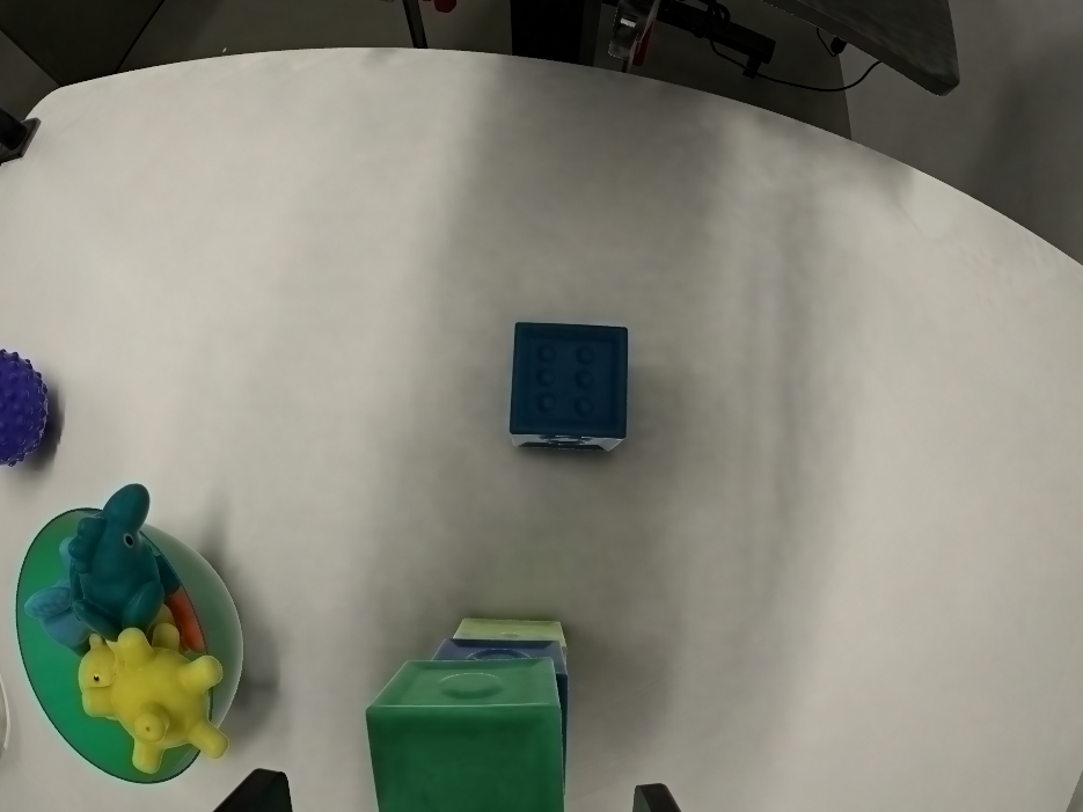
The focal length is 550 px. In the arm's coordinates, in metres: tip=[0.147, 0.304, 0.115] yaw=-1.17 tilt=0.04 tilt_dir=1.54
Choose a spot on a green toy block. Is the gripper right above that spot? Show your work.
Green toy block: at (426, 726)
Where the gripper would land: (469, 758)
Offset right in the image: about -0.011 m
Offset up in the image: about 0.009 m
Image right, in the arm's axes = (cos(yaw), sin(yaw)) = (cos(-1.17), sin(-1.17)) = (0.390, -0.921)
Image up, in the arm's axes = (-sin(yaw), cos(yaw)) = (0.921, 0.390)
Move = offset right * image right + offset up * image up = -0.011 * (0.390, -0.921) + 0.009 * (0.921, 0.390) = (0.004, 0.014) m
Goal = tip + move = (0.147, 0.304) + (0.004, 0.014) = (0.151, 0.318) m
Length of the move = sqrt(0.004^2 + 0.014^2) = 0.015 m
Lined up (within 0.02 m)? 0.015 < 0.02, so yes
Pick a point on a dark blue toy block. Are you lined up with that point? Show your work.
Dark blue toy block: at (561, 394)
Where the gripper would land: (469, 758)
Offset right in the image: about 0.030 m
Offset up in the image: about 0.121 m
Image right, in the arm's axes = (cos(yaw), sin(yaw)) = (cos(-1.17), sin(-1.17)) = (0.390, -0.921)
Image up, in the arm's axes = (-sin(yaw), cos(yaw)) = (0.921, 0.390)
Move = offset right * image right + offset up * image up = 0.030 * (0.390, -0.921) + 0.121 * (0.921, 0.390) = (0.123, 0.020) m
Goal = tip + move = (0.147, 0.304) + (0.123, 0.020) = (0.270, 0.324) m
Length of the move = sqrt(0.123^2 + 0.020^2) = 0.125 m
Lined up (within 0.02 m)? 0.125 >= 0.02, so no
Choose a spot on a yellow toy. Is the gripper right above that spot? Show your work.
Yellow toy: at (175, 686)
Where the gripper would land: (469, 758)
Offset right in the image: about -0.138 m
Offset up in the image: about -0.014 m (as if seen from straight overhead; perspective puts the point's pixel above the landing spot)
Image right, in the arm's axes = (cos(yaw), sin(yaw)) = (cos(-1.17), sin(-1.17)) = (0.390, -0.921)
Image up, in the arm's axes = (-sin(yaw), cos(yaw)) = (0.921, 0.390)
Move = offset right * image right + offset up * image up = -0.138 * (0.390, -0.921) + (-0.014) * (0.921, 0.390) = (-0.067, 0.122) m
Goal = tip + move = (0.147, 0.304) + (-0.067, 0.122) = (0.080, 0.426) m
Length of the move = sqrt((-0.067)^2 + 0.122^2) = 0.139 m
Lined up (within 0.02 m)? 0.139 >= 0.02, so no
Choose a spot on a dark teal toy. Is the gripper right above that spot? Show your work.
Dark teal toy: at (105, 558)
Where the gripper would land: (469, 758)
Offset right in the image: about -0.164 m
Offset up in the image: about 0.041 m
Image right, in the arm's axes = (cos(yaw), sin(yaw)) = (cos(-1.17), sin(-1.17)) = (0.390, -0.921)
Image up, in the arm's axes = (-sin(yaw), cos(yaw)) = (0.921, 0.390)
Move = offset right * image right + offset up * image up = -0.164 * (0.390, -0.921) + 0.041 * (0.921, 0.390) = (-0.026, 0.167) m
Goal = tip + move = (0.147, 0.304) + (-0.026, 0.167) = (0.121, 0.471) m
Length of the move = sqrt((-0.026)^2 + 0.167^2) = 0.169 m
Lined up (within 0.02 m)? 0.169 >= 0.02, so no
